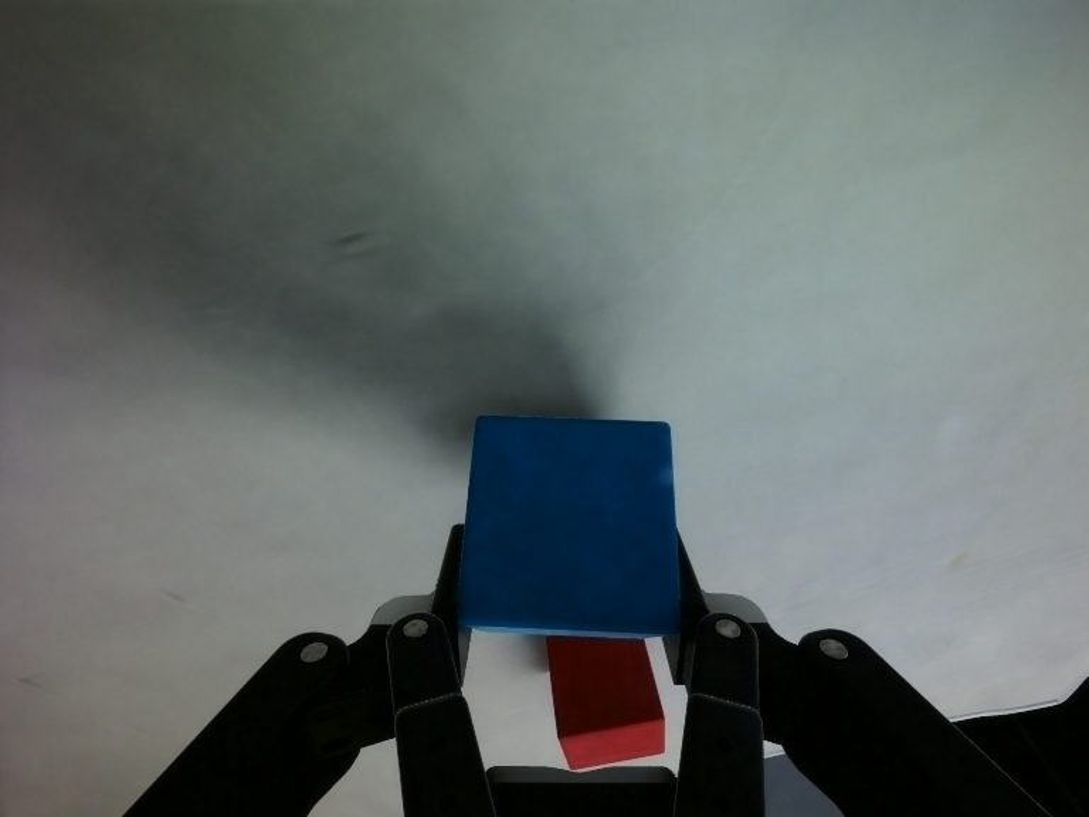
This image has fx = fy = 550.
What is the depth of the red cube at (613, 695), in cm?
26.2
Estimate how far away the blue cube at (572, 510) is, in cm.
12.7
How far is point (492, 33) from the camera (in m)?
0.114
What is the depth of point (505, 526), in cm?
12.7
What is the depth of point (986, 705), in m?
0.446
